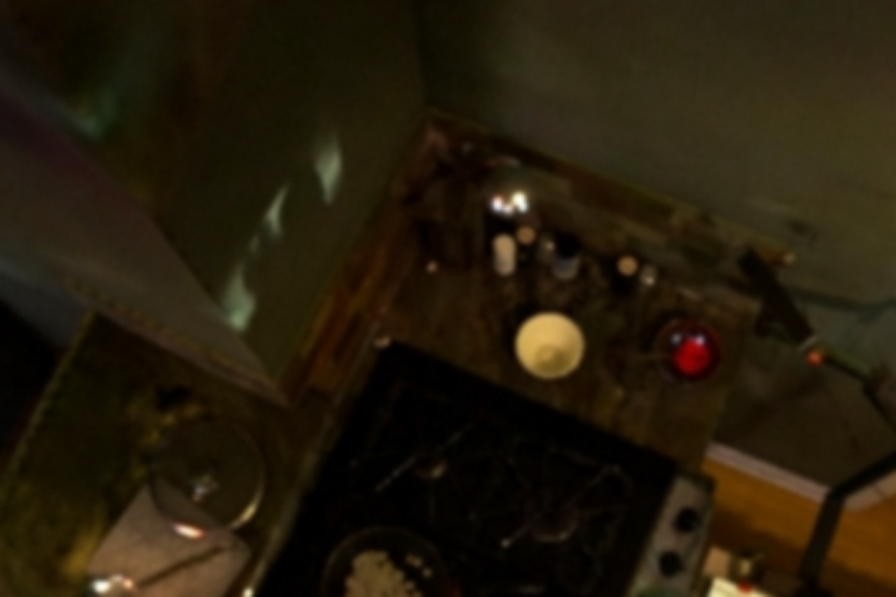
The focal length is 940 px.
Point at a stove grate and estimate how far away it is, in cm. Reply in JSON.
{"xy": [428, 525], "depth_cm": 151.2}
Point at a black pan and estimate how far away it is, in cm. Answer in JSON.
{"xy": [418, 548], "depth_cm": 147.8}
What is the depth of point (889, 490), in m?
2.22
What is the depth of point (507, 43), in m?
1.28
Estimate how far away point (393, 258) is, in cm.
164.5
